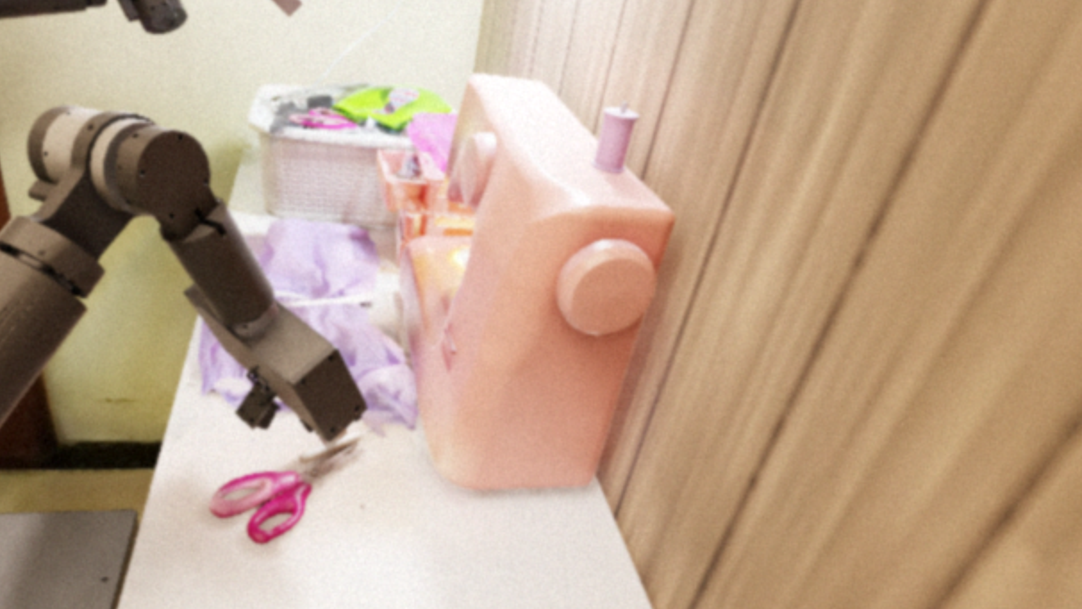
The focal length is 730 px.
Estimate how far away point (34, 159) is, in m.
0.466
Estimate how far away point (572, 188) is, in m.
0.574
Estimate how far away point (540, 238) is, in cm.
56.7
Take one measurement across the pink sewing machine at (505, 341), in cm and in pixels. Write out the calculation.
Physical size ≈ 37.3 cm
Endpoints: (458, 485), (578, 120)
Size in pixels = sqrt((578 - 458)^2 + (485 - 120)^2) = 384 px
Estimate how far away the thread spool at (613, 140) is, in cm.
59.4
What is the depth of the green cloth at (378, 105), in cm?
122.1
